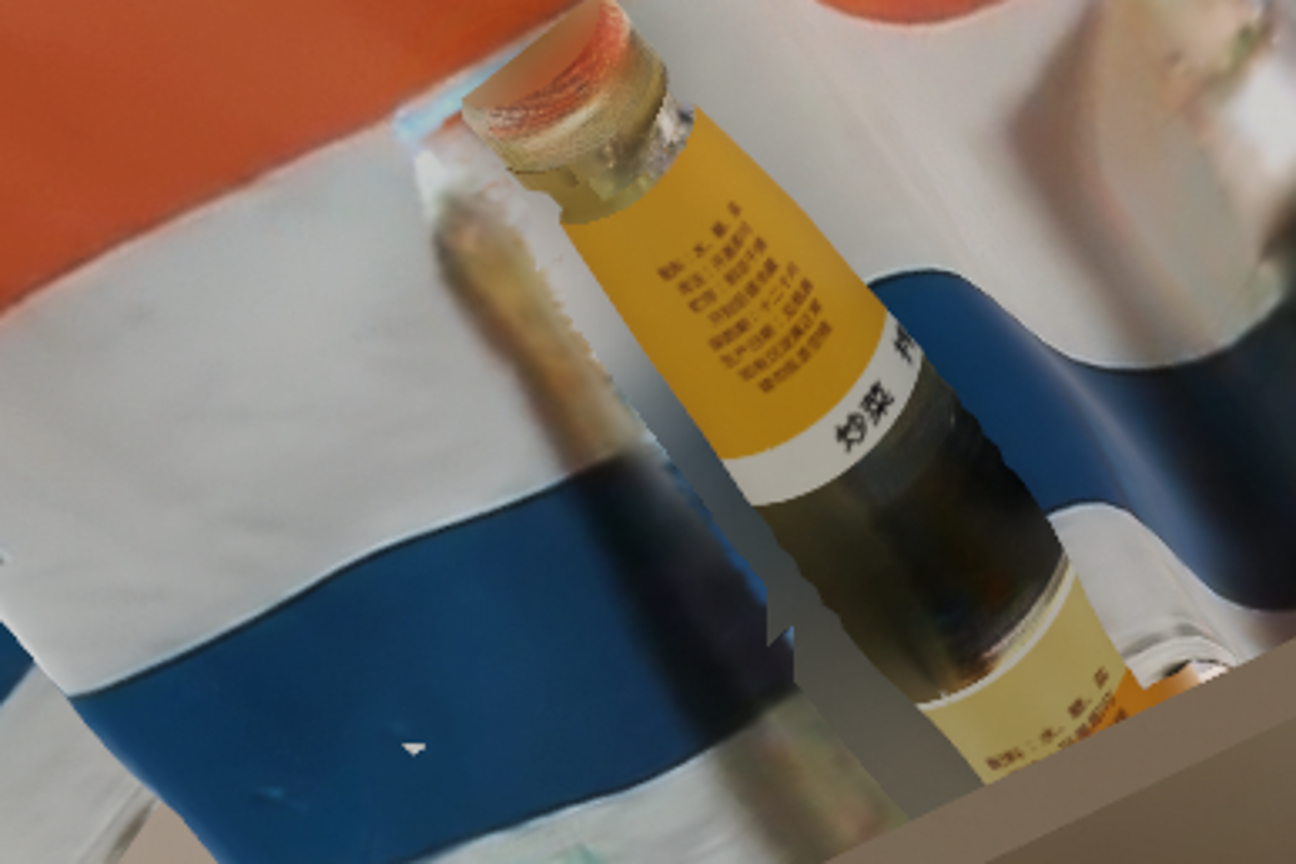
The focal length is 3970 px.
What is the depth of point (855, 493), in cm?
74.3
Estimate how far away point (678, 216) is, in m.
0.706
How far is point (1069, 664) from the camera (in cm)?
78.4
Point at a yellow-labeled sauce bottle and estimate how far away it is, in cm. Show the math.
Location: (899, 477)
Endpoints: (755, 509), (928, 361)
Size in pixels = sqrt((928 - 755)**2 + (509 - 361)**2) = 228 px
Physical size ~ 4.3 cm
Distance = focal length * physical size / size in pixels = 3970 * 4.3 / 228 = 74.9 cm
